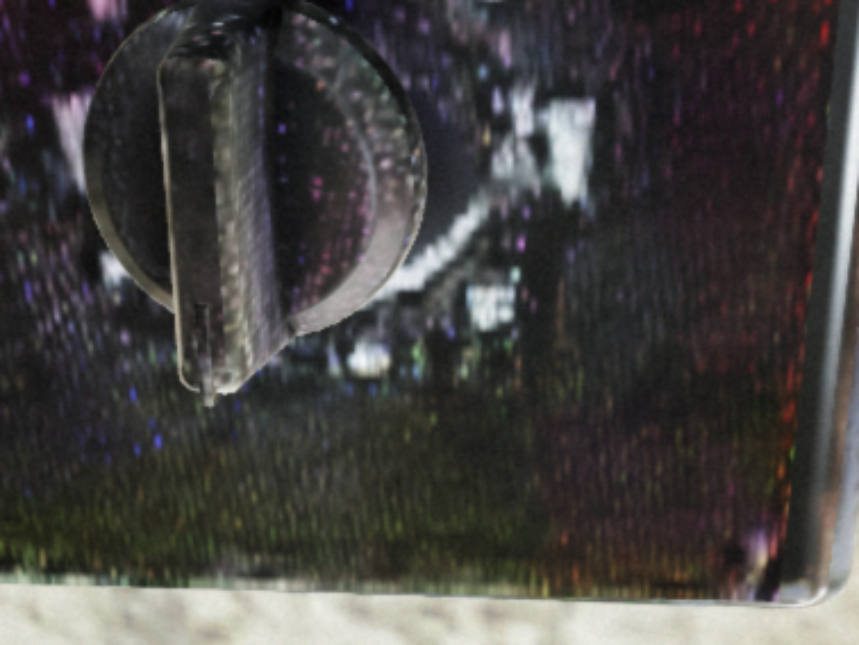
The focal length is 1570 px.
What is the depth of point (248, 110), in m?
0.176
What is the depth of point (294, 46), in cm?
18.2
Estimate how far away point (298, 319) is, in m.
0.195
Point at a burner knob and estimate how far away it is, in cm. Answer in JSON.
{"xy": [326, 173], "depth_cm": 18.5}
